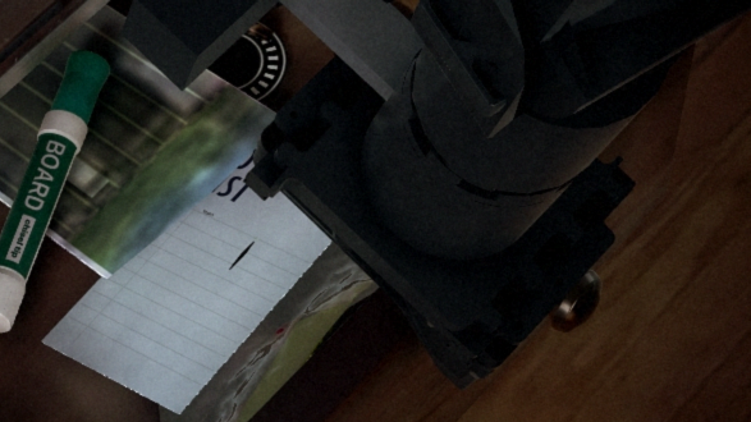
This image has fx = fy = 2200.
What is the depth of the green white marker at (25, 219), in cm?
80.5
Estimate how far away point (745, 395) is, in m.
1.432
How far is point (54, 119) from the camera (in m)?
0.851
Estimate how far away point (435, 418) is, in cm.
80.4
